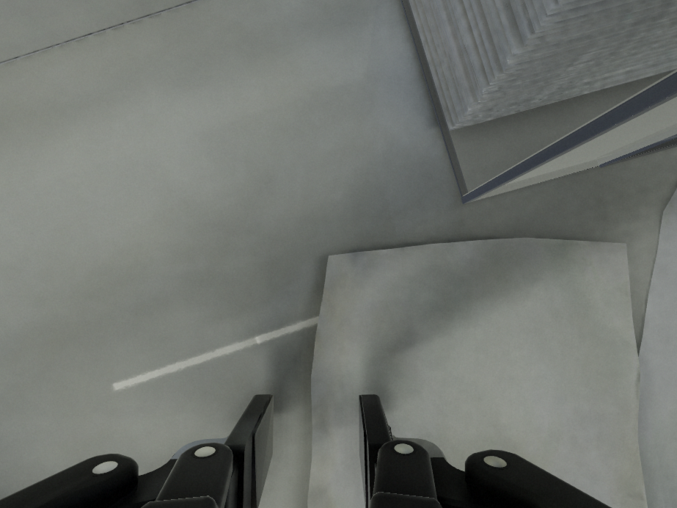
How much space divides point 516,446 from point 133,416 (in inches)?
5.75

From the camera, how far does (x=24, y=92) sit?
0.139 meters

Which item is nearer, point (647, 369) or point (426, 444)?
point (426, 444)

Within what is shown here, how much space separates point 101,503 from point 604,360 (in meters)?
0.160

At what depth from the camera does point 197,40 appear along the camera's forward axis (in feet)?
0.459

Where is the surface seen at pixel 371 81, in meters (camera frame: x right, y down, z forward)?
(0.013, -0.071, 0.139)

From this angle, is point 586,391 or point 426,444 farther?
point 586,391

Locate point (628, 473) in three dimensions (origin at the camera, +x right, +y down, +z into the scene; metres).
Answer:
(0.107, 0.081, 0.129)

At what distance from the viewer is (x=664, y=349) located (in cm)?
13.3

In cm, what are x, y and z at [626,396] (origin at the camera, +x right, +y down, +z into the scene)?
(10.8, 5.3, 13.1)

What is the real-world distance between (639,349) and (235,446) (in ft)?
0.494

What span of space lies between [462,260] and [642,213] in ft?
0.247

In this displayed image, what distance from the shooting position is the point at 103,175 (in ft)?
0.453

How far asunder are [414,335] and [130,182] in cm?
12.8

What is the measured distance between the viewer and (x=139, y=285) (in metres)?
0.136

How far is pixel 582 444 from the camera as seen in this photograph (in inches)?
5.19

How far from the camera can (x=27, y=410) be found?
13.5cm

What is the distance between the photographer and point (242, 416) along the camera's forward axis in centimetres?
10.4

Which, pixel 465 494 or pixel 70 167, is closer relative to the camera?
pixel 465 494

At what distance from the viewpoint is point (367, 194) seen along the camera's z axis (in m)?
0.137

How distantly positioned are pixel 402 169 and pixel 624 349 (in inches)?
4.29
